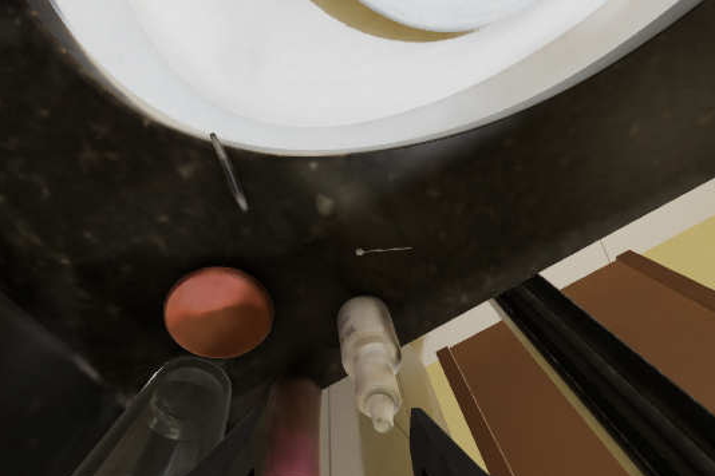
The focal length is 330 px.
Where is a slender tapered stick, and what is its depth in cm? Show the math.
Pixel: (230, 181)
Endpoints: (213, 132), (245, 211)
Size in the image = √((245 - 213)² + (211 - 132)²) = 85 px
Real size ≈ 4.0 cm
Distance from the camera = focal length × real size / size in the image = 330 × 4.0 / 85 = 15.5 cm
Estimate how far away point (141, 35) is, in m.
0.192
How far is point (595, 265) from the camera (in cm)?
122.7
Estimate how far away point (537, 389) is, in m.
1.002
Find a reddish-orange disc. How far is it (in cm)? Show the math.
Pixel: (239, 320)
Endpoints: (163, 312), (272, 312)
Size in the image = 272 - 163 = 109 px
Real size ≈ 5.7 cm
Distance from the camera = focal length × real size / size in the image = 330 × 5.7 / 109 = 17.3 cm
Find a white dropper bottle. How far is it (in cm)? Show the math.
Pixel: (363, 316)
Endpoints: (340, 340), (394, 332)
Size in the image = √((394 - 340)² + (340 - 332)²) = 55 px
Real size ≈ 2.8 cm
Distance from the camera = focal length × real size / size in the image = 330 × 2.8 / 55 = 16.8 cm
